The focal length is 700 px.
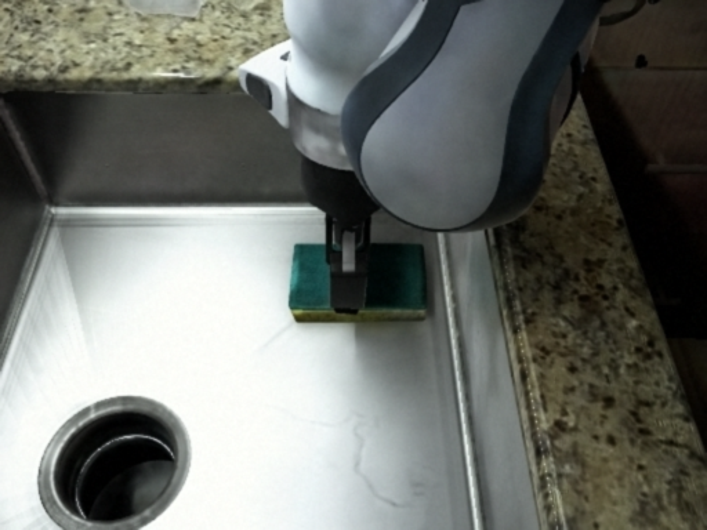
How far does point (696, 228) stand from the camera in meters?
1.078

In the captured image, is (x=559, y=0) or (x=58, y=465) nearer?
(x=559, y=0)

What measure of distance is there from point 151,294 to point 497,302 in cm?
32.5

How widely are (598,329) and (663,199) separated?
27.27 inches

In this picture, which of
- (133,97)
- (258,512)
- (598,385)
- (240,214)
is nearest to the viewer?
(598,385)

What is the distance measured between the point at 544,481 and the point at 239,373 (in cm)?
29.3

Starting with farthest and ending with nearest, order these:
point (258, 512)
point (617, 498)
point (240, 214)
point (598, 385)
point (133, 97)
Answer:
1. point (240, 214)
2. point (133, 97)
3. point (258, 512)
4. point (598, 385)
5. point (617, 498)

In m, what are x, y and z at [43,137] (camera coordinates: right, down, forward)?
(-0.274, -0.113, 0.618)

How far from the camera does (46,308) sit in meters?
0.616

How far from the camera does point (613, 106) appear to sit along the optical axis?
35.15 inches

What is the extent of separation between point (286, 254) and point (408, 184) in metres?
0.354

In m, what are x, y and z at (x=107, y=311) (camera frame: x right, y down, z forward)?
(-0.217, 0.041, 0.617)

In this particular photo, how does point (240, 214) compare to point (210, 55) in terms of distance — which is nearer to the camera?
point (210, 55)

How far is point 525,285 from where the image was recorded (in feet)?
1.446

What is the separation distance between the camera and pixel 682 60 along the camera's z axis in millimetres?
840

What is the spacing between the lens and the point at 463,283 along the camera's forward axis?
0.575 m

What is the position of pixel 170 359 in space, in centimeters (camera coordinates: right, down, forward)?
(-15.4, 7.9, 58.8)

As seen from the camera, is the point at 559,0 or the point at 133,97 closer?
the point at 559,0

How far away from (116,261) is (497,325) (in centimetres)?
37.2

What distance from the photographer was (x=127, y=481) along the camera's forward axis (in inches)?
25.69

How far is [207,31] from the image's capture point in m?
0.609

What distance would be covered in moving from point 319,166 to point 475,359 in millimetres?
186

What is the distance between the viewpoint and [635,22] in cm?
80.0
